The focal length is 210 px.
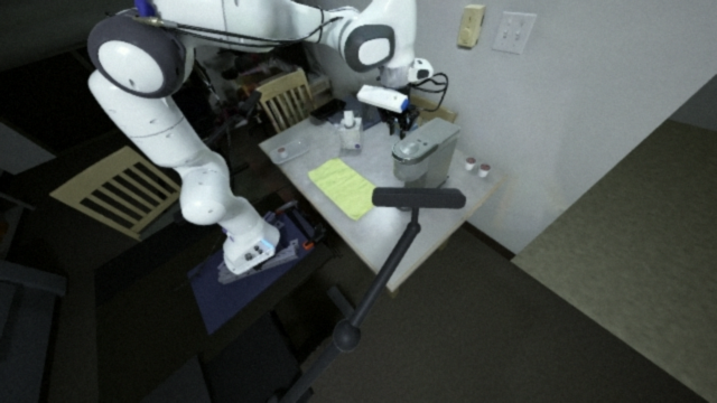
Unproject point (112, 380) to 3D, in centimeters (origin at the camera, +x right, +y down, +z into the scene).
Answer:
(-81.0, 58.8, 70.7)

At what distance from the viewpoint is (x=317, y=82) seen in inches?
73.87

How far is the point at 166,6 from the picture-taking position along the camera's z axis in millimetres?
322

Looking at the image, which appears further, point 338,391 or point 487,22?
point 338,391

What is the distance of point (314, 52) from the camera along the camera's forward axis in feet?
6.20

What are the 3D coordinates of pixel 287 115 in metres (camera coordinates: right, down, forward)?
(-0.596, -0.718, 1.797)

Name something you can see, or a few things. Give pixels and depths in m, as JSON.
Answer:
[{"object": "black tray", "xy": [338, 104], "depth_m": 1.519}, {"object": "tissue box", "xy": [355, 141], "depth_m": 1.181}, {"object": "clear plastic tray", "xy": [297, 147], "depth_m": 1.308}, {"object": "yellow cloth", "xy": [342, 188], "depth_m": 1.048}, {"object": "wooden chair", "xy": [287, 83], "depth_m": 1.687}, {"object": "gray coffee maker", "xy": [416, 156], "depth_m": 0.686}]

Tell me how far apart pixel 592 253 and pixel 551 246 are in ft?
0.74

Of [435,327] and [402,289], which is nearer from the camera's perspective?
[435,327]

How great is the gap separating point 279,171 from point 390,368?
2.00 m

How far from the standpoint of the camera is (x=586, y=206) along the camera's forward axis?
5.364 ft

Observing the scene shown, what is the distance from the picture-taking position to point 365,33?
1.402 feet

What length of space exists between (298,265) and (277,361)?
30.8 centimetres

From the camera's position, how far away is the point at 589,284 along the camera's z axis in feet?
4.34

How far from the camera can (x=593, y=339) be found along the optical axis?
3.825 ft

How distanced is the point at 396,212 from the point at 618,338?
143.6 cm

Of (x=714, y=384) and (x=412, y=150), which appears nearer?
(x=412, y=150)

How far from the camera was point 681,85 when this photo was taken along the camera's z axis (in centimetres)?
57.5
